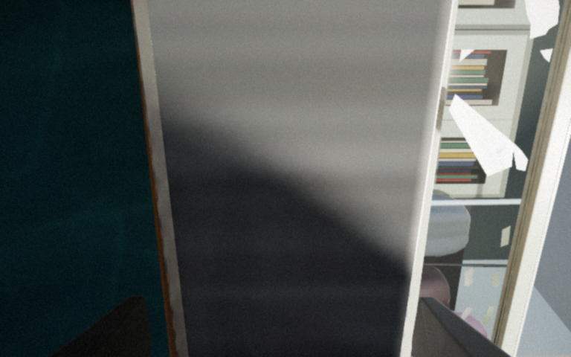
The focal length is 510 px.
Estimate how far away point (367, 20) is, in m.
0.037
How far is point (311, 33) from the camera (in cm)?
3.7
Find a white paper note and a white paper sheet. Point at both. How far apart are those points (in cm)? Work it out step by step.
White paper note: pixel (541, 10), depth ≈ 73.5 cm
White paper sheet: pixel (485, 137), depth ≈ 77.4 cm
Difference in the image plane ≈ 19.2 cm
Depth difference = 77.4 - 73.5 = 3.9 cm
Distance = sqrt(difference in the image plane^2 + depth difference^2) = sqrt(19.2^2 + 3.9^2) = 19.6 cm
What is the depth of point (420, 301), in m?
0.105
